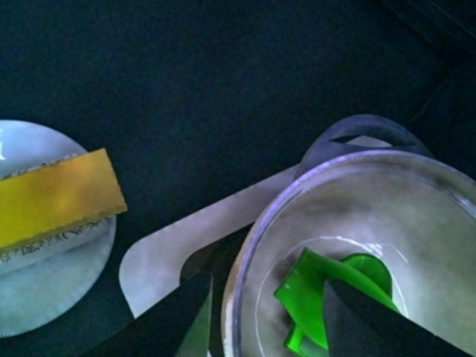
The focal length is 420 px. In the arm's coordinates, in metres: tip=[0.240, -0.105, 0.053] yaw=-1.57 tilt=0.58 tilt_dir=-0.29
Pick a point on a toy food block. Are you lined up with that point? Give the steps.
Toy food block: at (79, 239)
Where the gripper would land: (227, 298)
Offset right in the picture ~ -0.062 m
Offset up in the picture ~ 0.022 m
Picture right, in the arm's axes = (cos(yaw), sin(yaw)) = (cos(-1.57), sin(-1.57)) = (0.001, -1.000)
Picture up, in the arm's axes = (-sin(yaw), cos(yaw)) = (1.000, 0.001)
Move = offset right * picture right + offset up * picture up = -0.062 * (0.001, -1.000) + 0.022 * (1.000, 0.001) = (0.022, 0.062) m
Goal = tip + move = (0.240, -0.105) + (0.022, 0.062) = (0.262, -0.043) m
Length of the move = sqrt(0.022**2 + 0.062**2) = 0.066 m
Lined up (within 0.02 m)? 0.066 >= 0.02, so no
